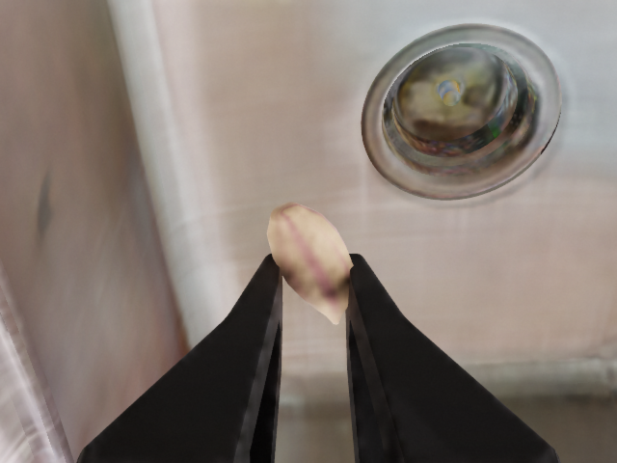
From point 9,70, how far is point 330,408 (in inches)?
13.10

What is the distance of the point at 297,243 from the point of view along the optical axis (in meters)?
0.138

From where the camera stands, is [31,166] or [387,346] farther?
[31,166]

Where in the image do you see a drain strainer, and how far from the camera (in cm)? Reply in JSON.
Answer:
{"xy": [493, 104], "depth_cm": 42.0}

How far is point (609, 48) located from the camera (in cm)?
35.9

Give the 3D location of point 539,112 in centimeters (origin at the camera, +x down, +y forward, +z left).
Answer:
(-6.5, 39.0, -12.7)

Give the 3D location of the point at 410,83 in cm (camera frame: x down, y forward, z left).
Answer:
(-8.6, 41.1, -5.9)

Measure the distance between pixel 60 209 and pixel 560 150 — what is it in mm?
276

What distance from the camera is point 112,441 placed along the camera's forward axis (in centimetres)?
8.9

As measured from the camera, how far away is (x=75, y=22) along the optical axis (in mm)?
266

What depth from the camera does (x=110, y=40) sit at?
12.08 inches

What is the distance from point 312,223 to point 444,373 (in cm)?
4.5

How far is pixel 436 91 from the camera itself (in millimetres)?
414

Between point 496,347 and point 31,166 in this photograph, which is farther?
point 496,347

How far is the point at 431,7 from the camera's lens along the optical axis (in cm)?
34.7

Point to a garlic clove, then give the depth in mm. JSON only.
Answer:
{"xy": [294, 239], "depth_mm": 139}

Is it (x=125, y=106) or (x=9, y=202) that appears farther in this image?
(x=125, y=106)

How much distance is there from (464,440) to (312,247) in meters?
0.058

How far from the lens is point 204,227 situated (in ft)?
1.340
